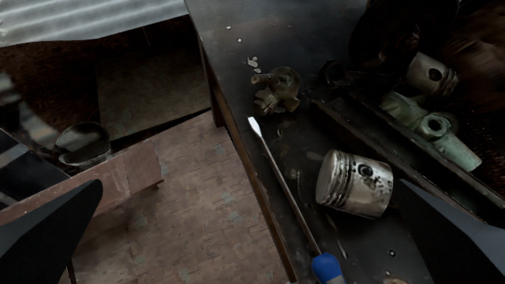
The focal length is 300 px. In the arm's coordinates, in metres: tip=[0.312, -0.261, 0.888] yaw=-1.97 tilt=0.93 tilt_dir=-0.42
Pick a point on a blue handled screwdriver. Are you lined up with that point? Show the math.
Blue handled screwdriver: pixel (327, 268)
Spot straight below the gripper: (246, 275)
Gap right in the picture ≈ 0.065 m
Gap up in the picture ≈ -0.025 m (measured in the arm's xy plane; from this camera angle, the point appears above the landing spot)
Picture right, in the arm's axes = (cos(yaw), sin(yaw)) = (cos(-1.97), sin(-1.97)) = (-0.389, -0.921)
Picture up, in the arm's axes = (-sin(yaw), cos(yaw)) = (0.921, -0.389)
Move = gap right · picture right + gap up · picture up = 0.065 · (-0.389, -0.921) + (-0.025) · (0.921, -0.389) = (-0.048, -0.050) m
Target = tip + move = (0.312, -0.261) + (-0.048, -0.050) = (0.264, -0.311) m
Length of the move = √((-0.048)² + (-0.050)²) = 0.069 m
Lined up (within 0.02 m)? 0.069 ≥ 0.02, so no
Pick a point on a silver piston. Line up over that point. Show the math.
Silver piston: pixel (432, 82)
Spot straight below the gripper: (246, 275)
Gap right in the picture ≈ 0.181 m
Gap up in the picture ≈ 0.142 m
Picture right, in the arm's axes = (cos(yaw), sin(yaw)) = (cos(-1.97), sin(-1.97)) = (-0.389, -0.921)
Picture up, in the arm's axes = (-sin(yaw), cos(yaw)) = (0.921, -0.389)
Move = gap right · picture right + gap up · picture up = 0.181 · (-0.389, -0.921) + 0.142 · (0.921, -0.389) = (0.060, -0.222) m
Target = tip + move = (0.312, -0.261) + (0.060, -0.222) = (0.372, -0.483) m
Length of the move = √(0.060² + (-0.222)²) = 0.230 m
Lined up before the move (within 0.02 m)? 0.230 ≥ 0.02, so no
